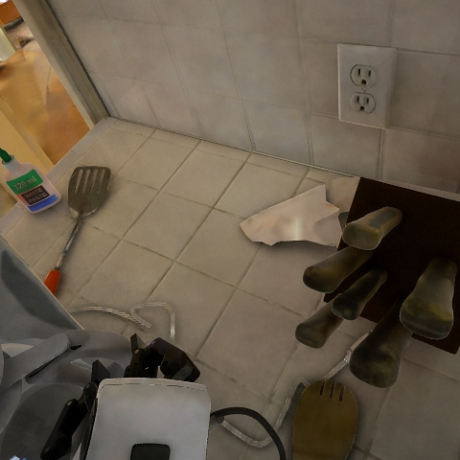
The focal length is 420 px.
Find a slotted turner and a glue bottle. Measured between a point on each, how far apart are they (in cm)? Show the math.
Slotted turner: pixel (94, 199), depth ~ 74.7 cm
Glue bottle: pixel (32, 195), depth ~ 73.7 cm
Gap across the image ~ 10.6 cm
Depth gap = 74.7 - 73.7 = 1.0 cm
Total distance = sqrt(gap across the image**2 + depth gap**2) = sqrt(10.6**2 + 1.0**2) = 10.6 cm
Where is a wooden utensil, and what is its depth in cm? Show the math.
Location: (333, 420)
Opposite edges: (293, 419), (357, 419)
Apparent span = 357 - 293 = 64 px
Real span ~ 6.8 cm
Depth = focal length * real span / apparent span = 420 * 6.8 / 64 = 44.6 cm
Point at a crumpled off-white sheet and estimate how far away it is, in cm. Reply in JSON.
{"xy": [287, 220], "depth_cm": 61.1}
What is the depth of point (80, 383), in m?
0.405
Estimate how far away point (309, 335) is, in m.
0.292
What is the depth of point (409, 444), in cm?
43.1
